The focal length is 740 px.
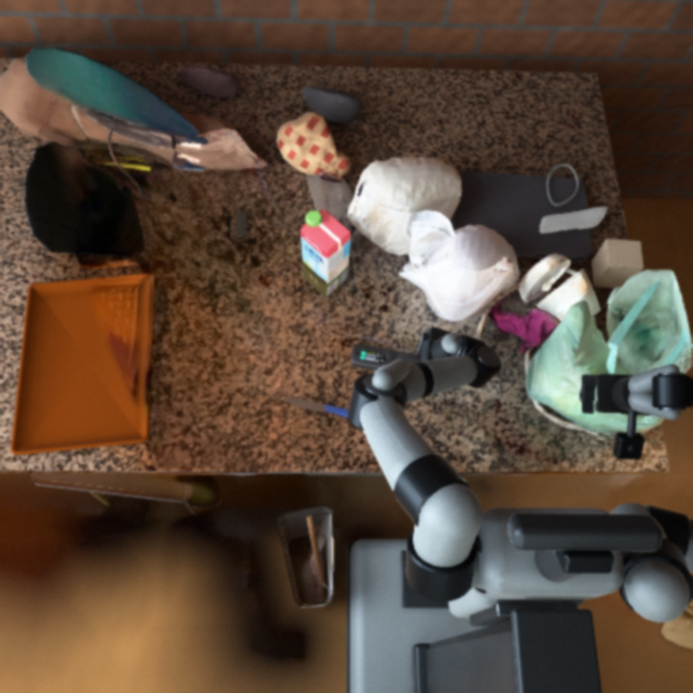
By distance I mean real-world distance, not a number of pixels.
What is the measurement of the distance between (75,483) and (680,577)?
140.1 cm

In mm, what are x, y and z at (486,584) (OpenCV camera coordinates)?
(190, 322, 1001)

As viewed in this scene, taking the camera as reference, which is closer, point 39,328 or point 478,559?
point 478,559

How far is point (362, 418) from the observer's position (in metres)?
1.13

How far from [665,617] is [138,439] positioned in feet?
3.37

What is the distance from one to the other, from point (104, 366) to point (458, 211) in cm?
89.4

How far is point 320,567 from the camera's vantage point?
173.3 cm

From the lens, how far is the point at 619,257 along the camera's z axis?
1650 mm

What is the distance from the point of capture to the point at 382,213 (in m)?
1.63

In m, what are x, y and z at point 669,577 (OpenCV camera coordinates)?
(0.422, 0.301, 0.963)

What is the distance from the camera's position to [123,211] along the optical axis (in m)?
1.72

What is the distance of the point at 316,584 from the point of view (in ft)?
7.16

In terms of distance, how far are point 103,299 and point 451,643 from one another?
3.507 ft

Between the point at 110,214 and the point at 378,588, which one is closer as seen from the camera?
the point at 110,214

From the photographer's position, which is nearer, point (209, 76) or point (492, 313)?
point (492, 313)

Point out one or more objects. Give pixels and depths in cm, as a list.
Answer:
- white plastic bag (462, 268): 151.7 cm
- checked bag (307, 145): 176.9 cm
- milk carton (333, 249): 152.3 cm
- dark bag (81, 224): 170.6 cm

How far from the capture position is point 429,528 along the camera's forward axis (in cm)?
93.6

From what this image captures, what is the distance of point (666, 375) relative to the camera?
1138 mm
